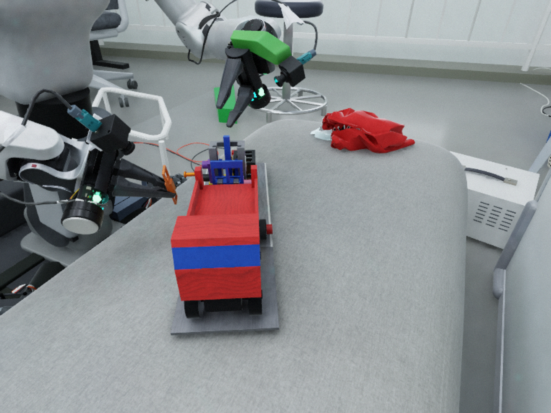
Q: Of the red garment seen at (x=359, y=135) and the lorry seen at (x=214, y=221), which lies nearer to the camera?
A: The lorry
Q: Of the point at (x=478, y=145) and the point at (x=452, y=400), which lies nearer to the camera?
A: The point at (x=452, y=400)
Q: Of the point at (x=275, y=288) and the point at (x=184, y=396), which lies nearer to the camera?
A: The point at (x=184, y=396)
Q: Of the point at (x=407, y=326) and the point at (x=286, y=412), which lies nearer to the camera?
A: The point at (x=286, y=412)
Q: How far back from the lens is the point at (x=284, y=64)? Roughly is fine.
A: 21 in
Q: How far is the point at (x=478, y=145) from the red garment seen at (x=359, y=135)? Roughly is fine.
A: 51 in
